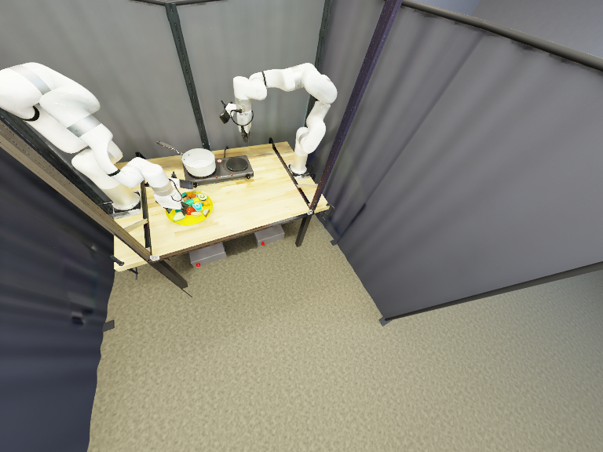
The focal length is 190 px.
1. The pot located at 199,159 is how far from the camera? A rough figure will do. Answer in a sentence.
The camera is 1.2 m from the pot located at 199,159.
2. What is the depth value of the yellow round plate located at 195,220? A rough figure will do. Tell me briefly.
1.1 m from the camera.
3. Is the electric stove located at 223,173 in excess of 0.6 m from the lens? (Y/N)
Y
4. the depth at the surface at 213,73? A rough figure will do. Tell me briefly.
Around 1.1 m.
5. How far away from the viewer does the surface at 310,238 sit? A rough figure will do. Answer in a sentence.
That's 2.1 m.
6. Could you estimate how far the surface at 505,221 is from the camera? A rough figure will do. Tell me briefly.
0.8 m or so.
